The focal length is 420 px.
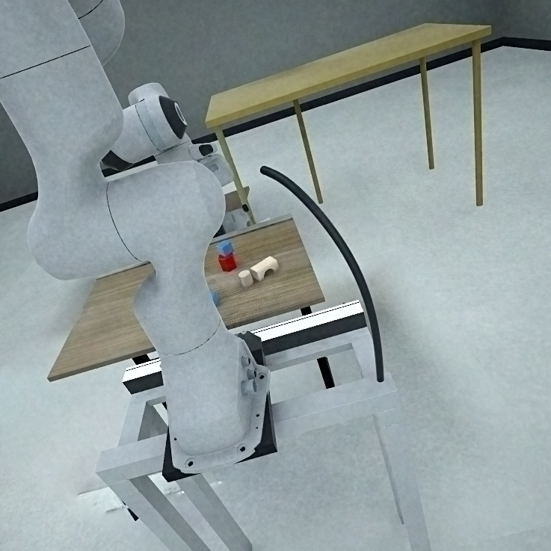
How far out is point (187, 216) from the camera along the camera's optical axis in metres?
0.496

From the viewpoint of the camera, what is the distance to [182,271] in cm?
53.6

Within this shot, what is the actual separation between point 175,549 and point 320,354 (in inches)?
19.42

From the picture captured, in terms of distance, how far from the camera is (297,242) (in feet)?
3.579

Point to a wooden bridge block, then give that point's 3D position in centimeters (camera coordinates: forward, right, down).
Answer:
[268,265], at (99.0, -1.8, -2.5)

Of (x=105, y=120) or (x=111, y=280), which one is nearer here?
(x=105, y=120)

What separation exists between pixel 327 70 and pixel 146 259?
6.306ft

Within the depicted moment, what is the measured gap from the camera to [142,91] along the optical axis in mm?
826

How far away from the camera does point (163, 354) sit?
610 mm

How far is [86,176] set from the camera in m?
0.466

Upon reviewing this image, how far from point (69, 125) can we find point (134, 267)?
0.863m

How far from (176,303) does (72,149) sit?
22.4cm

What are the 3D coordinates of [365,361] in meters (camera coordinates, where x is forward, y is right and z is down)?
(0.754, 0.164, 0.156)

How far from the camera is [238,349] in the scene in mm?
657

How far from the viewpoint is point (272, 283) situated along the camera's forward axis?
96.6 cm

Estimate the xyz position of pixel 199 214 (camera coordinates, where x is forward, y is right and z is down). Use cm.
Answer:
(50.0, -9.1, -7.4)

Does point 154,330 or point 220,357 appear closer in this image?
point 154,330
